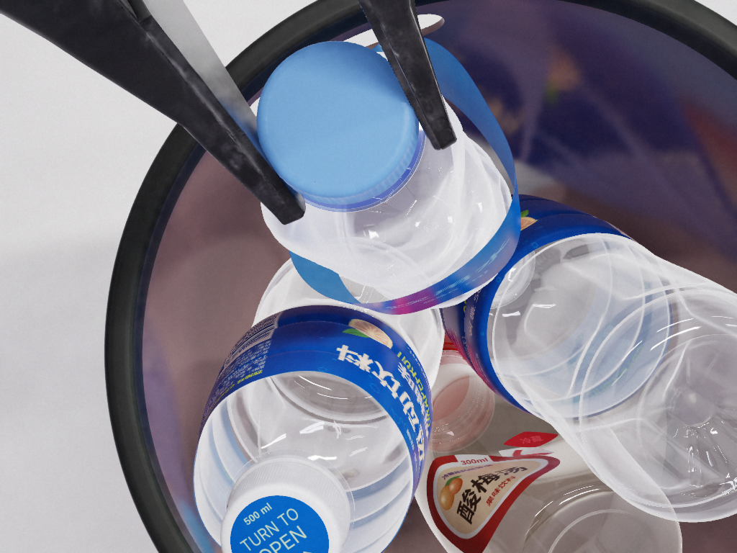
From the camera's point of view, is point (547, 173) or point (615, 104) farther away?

point (547, 173)

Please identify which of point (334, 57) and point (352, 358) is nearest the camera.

point (334, 57)

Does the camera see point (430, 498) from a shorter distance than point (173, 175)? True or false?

false

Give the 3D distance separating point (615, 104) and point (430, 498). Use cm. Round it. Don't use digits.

fourteen centimetres

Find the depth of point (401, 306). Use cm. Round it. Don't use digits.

fifty-two centimetres

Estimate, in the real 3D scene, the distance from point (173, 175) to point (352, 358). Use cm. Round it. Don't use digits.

eight centimetres

